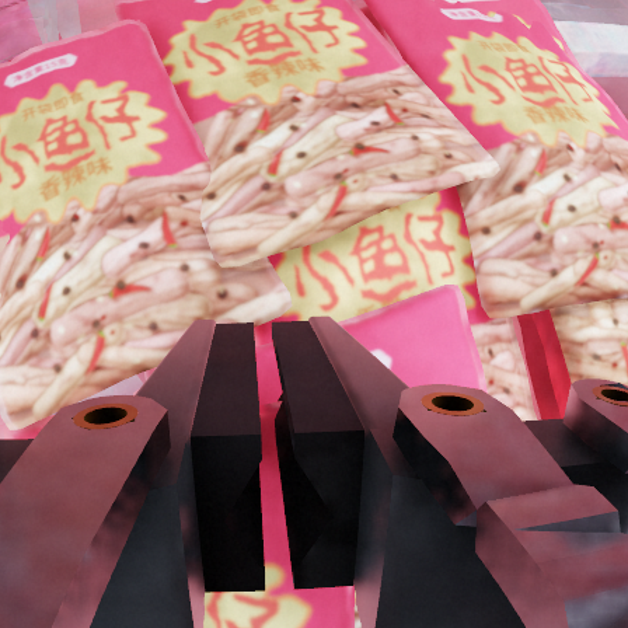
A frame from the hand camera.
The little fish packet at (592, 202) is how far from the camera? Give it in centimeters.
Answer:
13.7 cm from the camera.
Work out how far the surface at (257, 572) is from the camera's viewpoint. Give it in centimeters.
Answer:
The depth is 5.8 cm.
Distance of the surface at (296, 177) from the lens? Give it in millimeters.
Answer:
127 mm, roughly.
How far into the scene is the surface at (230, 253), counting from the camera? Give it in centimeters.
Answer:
12.0 cm.
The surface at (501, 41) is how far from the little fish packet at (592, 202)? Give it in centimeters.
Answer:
Looks like 7.0 cm.
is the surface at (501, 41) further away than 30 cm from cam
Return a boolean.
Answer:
False
